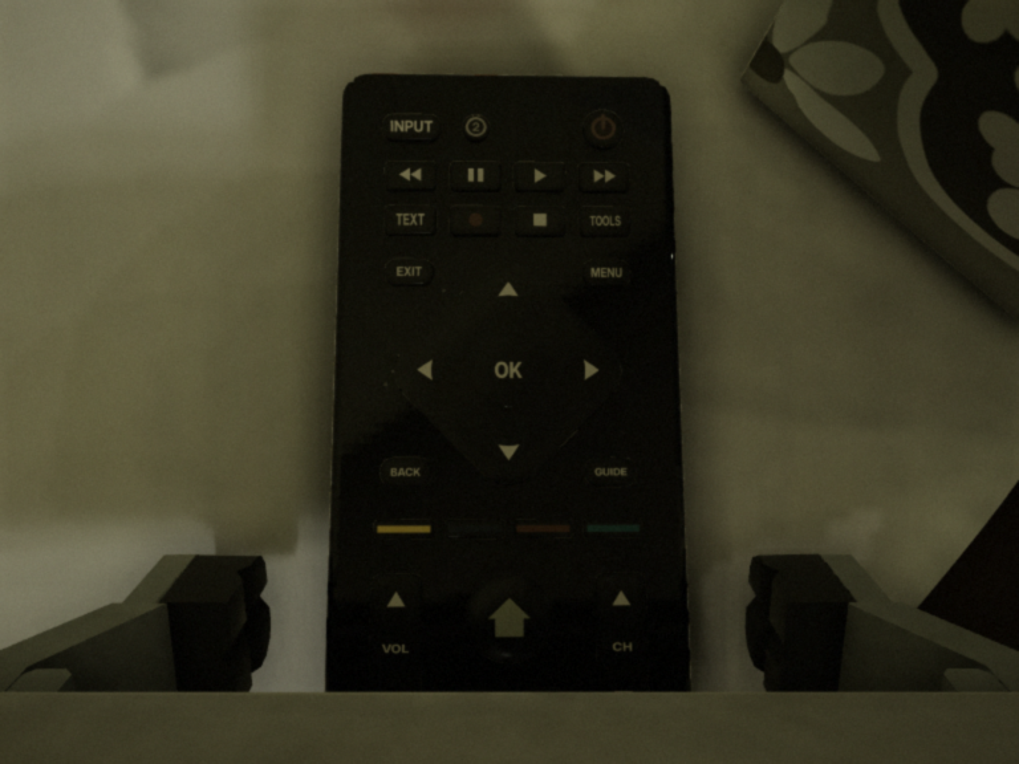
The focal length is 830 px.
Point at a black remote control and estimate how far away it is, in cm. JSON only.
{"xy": [540, 519], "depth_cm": 12.6}
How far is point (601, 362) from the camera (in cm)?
13.0
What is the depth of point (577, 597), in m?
0.12
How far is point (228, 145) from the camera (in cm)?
16.4
